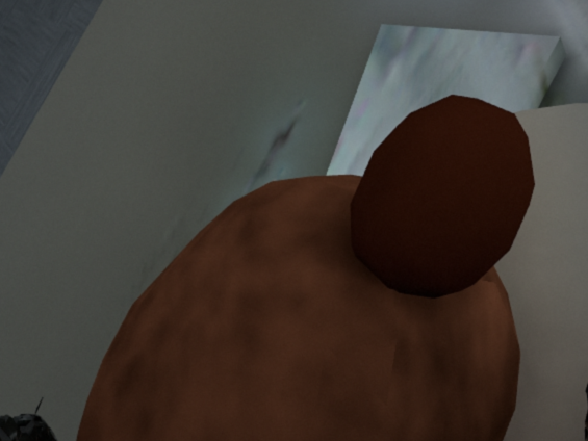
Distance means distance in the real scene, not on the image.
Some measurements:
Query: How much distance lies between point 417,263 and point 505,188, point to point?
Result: 1.5 cm
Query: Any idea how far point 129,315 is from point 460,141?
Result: My estimate is 6.4 cm.
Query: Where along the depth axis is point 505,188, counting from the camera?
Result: Estimated at 7.1 cm.
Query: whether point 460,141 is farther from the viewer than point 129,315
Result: Nope
